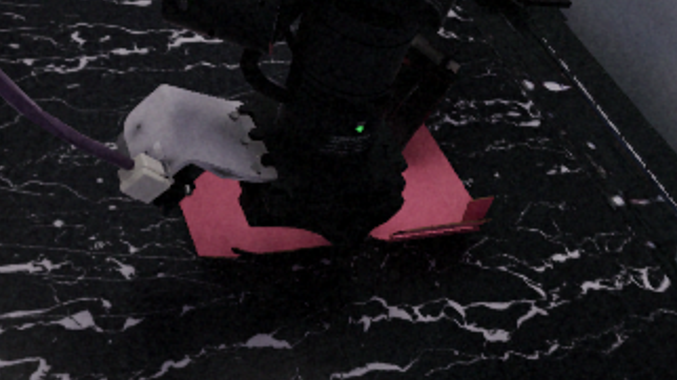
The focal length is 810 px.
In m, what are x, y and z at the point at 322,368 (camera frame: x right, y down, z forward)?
(-0.009, 0.112, 0.502)

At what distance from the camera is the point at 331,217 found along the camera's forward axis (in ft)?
1.732

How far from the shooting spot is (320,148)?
45.4 centimetres

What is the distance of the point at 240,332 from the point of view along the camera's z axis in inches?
20.04

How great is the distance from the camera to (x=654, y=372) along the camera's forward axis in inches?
22.07

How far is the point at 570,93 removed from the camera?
0.823m

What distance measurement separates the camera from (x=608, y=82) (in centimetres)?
85.2

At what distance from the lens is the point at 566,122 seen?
781mm

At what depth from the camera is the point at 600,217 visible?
2.231 feet

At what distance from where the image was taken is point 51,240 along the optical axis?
1.743ft
